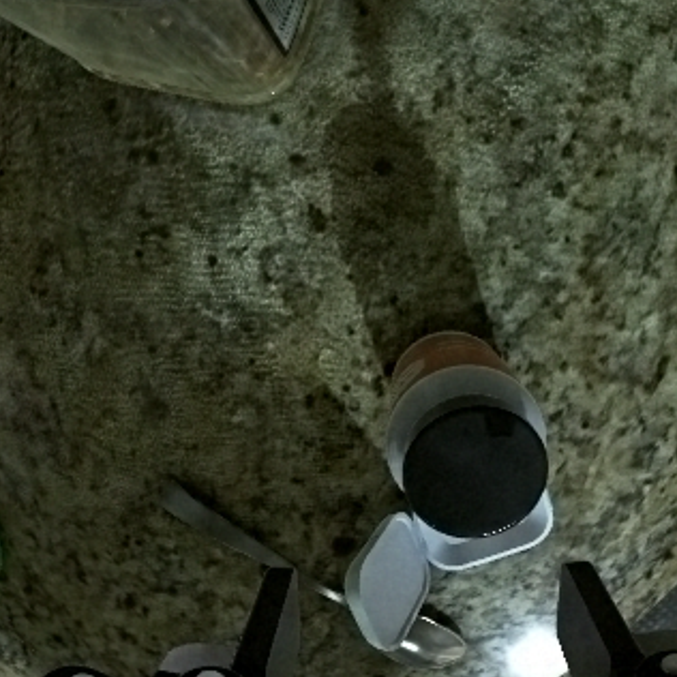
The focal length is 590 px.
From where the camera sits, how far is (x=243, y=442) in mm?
273

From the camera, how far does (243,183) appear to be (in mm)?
254

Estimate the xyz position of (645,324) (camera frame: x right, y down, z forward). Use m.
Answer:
(0.139, -0.002, 0.244)

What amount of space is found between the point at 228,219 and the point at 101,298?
2.97 inches

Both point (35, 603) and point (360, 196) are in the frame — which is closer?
point (360, 196)

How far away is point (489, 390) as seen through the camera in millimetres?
170

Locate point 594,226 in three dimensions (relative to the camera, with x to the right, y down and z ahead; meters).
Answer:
(0.113, -0.047, 0.239)

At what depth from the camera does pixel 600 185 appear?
23.6cm

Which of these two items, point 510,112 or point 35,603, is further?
point 35,603

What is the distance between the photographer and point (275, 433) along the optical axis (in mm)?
270

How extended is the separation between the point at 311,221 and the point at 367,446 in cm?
10.4

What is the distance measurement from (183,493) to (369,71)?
0.703 feet

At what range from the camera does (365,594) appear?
211 millimetres

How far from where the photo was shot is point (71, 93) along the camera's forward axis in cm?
25.7

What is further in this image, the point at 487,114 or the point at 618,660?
the point at 487,114

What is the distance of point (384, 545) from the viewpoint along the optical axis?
0.23 meters

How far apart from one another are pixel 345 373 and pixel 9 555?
0.779 feet
